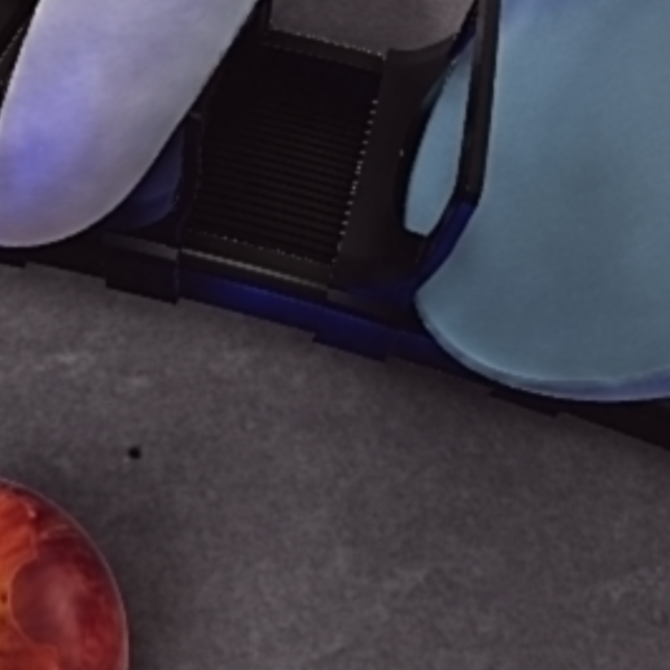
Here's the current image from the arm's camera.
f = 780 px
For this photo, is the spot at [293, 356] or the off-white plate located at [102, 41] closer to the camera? the off-white plate located at [102, 41]
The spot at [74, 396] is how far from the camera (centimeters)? 21.6 centimeters
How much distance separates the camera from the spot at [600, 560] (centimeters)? 22.1 centimeters
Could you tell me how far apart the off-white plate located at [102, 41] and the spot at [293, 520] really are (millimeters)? 143 millimeters
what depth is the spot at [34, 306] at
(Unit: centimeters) 22.8 centimeters
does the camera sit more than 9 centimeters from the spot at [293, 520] yes
